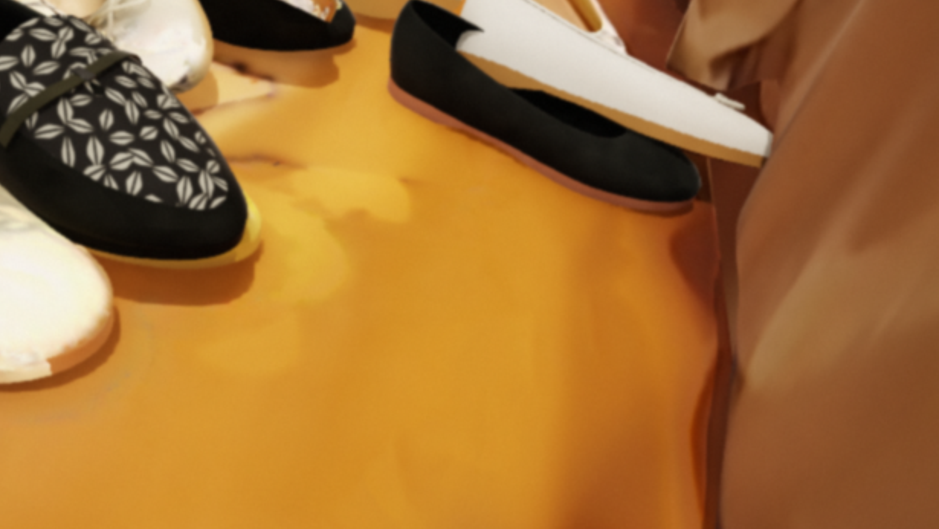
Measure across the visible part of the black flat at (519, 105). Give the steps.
Physical size ≈ 21.6 cm
Edge pixels: (390, 41), (696, 194)
Apparent size = √((696 - 390)² + (194 - 41)²) = 342 px
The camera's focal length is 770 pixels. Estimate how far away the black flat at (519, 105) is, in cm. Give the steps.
Distance from the camera = focal length × physical size / apparent size = 770 × 21.6 / 342 = 48.6 cm
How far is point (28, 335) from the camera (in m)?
0.303
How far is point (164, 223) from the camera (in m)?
0.329
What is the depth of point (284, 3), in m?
0.515
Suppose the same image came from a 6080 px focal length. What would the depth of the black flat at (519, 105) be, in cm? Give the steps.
Distance from the camera = focal length × physical size / apparent size = 6080 × 21.6 / 342 = 384.0 cm
